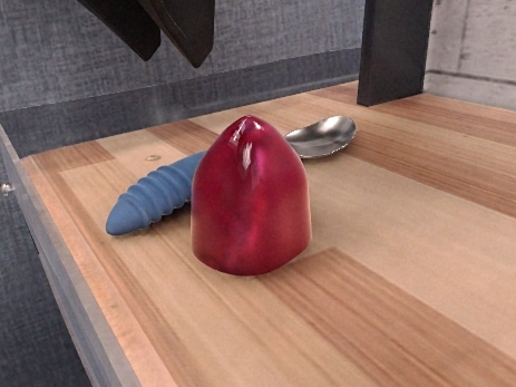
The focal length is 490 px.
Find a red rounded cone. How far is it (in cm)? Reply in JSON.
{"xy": [255, 175], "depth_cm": 13.8}
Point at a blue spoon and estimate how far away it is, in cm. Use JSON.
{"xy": [157, 186], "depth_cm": 18.1}
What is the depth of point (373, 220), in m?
0.173
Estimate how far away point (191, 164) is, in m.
0.191
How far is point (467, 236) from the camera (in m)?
0.158
